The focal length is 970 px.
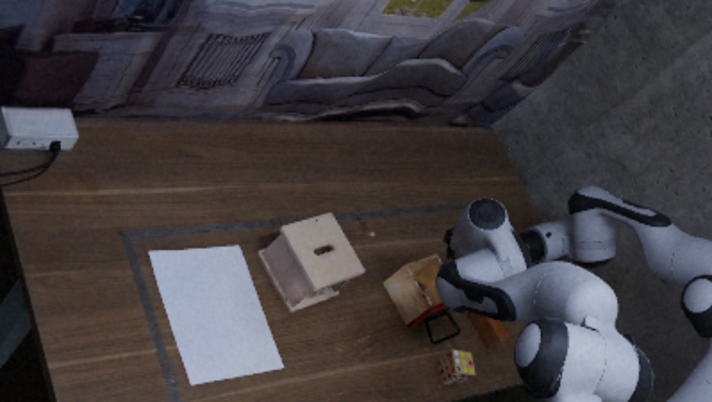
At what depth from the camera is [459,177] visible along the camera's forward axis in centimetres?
259.7

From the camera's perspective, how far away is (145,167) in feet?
6.585

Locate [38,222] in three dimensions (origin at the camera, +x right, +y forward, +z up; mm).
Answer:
(-588, 1793, -40)

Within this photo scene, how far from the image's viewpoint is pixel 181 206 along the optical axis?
2005 millimetres

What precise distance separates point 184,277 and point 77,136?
0.345 meters

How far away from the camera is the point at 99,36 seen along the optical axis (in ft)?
5.769

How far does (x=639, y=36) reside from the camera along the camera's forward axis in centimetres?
246.2

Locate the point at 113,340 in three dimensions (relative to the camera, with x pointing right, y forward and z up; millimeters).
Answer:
(-438, 1751, -251)

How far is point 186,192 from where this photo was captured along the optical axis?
2.034 meters

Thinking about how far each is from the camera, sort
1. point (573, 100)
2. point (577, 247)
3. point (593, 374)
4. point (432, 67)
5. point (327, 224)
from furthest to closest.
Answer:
1. point (573, 100)
2. point (432, 67)
3. point (577, 247)
4. point (327, 224)
5. point (593, 374)

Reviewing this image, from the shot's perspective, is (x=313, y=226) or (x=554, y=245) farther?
(x=554, y=245)

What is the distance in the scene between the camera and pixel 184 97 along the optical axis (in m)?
2.061

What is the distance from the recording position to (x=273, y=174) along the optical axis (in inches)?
86.94

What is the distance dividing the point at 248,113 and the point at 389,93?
40.7 centimetres

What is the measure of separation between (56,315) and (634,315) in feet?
4.828

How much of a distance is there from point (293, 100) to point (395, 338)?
23.24 inches

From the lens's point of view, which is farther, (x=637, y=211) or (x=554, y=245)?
(x=554, y=245)

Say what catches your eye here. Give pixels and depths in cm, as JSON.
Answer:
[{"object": "white paper", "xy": [222, 306], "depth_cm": 192.7}, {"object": "white box", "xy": [29, 131], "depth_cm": 183.0}, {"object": "wooden puzzle cube", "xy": [454, 367], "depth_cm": 212.9}, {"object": "drawer", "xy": [420, 299], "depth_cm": 214.7}]
